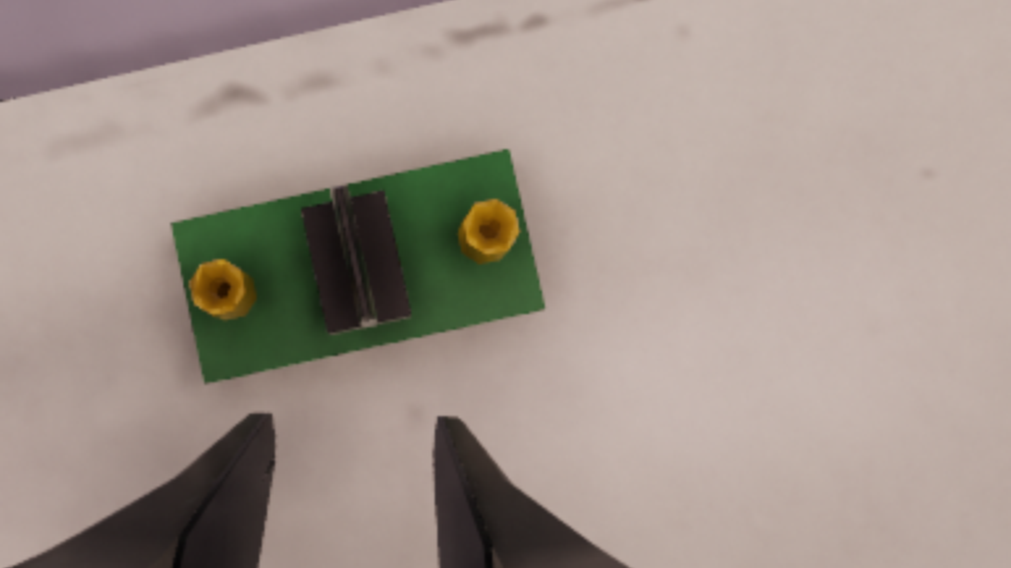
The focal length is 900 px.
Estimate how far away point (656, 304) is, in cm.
24.1
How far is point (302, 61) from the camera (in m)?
0.24
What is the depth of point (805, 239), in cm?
24.1
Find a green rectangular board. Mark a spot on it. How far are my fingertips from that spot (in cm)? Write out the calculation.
Where the fingertips would meet: pixel (351, 409), depth ≈ 14.9 cm
Green rectangular board: pixel (470, 218), depth ≈ 20.2 cm
Forward = object depth - fingertip depth = 20.2 - 14.9 = 5.3 cm
Right of the fingertips ≈ 2.5 cm
Down from the fingertips ≈ -3.8 cm
Distance = √(forward² + right² + down²) = √(5.3² + 2.5² + (-3.8)²) = 7.0 cm
